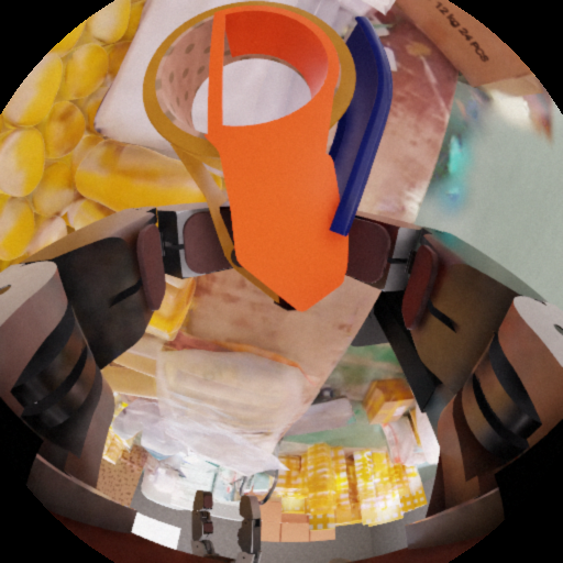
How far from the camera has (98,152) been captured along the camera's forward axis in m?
0.221

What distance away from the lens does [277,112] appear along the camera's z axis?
0.222 m

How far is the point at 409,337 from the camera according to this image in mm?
583

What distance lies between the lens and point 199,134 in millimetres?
71

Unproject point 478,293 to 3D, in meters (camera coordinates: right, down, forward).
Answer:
(0.051, 0.003, 0.043)

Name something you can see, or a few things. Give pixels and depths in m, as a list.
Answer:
- plastic packaging sheet (250, 454): 0.479 m

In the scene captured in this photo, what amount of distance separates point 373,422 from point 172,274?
1.899m

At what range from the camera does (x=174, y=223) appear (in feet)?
0.296

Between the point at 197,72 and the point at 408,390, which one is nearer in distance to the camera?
the point at 197,72

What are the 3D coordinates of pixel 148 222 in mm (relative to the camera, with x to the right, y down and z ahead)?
(-48, -22, 71)

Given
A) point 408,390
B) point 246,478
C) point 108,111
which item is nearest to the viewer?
point 108,111

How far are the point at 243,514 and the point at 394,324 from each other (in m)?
0.694

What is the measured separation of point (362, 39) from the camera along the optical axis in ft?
0.189

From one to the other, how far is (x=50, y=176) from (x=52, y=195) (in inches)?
1.21

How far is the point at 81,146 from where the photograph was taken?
21.1cm

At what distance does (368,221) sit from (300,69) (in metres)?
0.098

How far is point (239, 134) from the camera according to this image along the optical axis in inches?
2.75

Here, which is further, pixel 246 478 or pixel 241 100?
pixel 246 478
